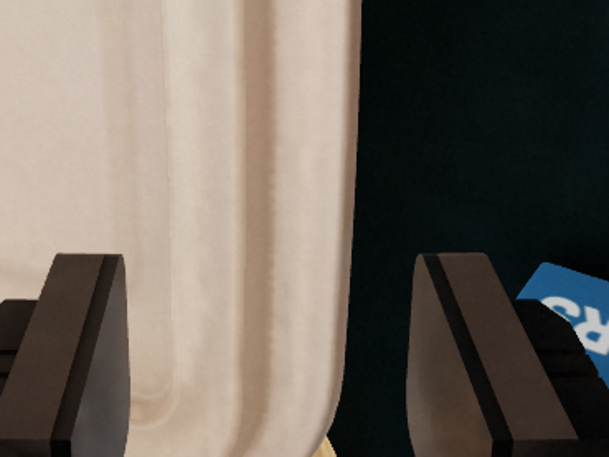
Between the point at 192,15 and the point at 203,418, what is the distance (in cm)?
6.3

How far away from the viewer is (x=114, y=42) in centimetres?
16.8

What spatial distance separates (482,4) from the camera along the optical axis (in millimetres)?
200

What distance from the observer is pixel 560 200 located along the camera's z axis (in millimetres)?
207

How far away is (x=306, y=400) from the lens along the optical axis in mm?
178

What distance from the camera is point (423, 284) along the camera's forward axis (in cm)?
12.1

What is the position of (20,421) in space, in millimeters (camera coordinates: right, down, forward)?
(-22, 15, 92)

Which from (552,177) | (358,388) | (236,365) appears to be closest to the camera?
(236,365)

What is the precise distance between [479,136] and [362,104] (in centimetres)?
2.3

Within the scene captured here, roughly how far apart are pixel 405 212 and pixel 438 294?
0.355 feet

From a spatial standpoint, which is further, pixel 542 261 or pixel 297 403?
pixel 542 261

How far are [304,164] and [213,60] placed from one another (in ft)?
0.063

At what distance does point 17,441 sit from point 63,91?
9.4 centimetres

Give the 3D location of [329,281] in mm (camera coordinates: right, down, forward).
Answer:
(4, 8, 169)

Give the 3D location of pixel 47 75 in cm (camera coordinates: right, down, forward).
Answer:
(-3.9, -2.3, 17.5)

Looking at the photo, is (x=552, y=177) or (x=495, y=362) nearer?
(x=495, y=362)

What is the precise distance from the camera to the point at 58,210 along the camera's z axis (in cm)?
18.4

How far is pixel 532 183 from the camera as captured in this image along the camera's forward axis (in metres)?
0.208

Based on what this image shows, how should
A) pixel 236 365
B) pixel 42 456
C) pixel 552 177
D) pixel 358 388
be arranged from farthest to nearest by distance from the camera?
1. pixel 358 388
2. pixel 552 177
3. pixel 236 365
4. pixel 42 456

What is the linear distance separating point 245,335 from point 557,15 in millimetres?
74

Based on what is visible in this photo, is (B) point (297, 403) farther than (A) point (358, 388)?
No

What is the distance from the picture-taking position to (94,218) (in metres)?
0.181

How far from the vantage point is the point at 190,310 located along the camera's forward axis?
0.577ft
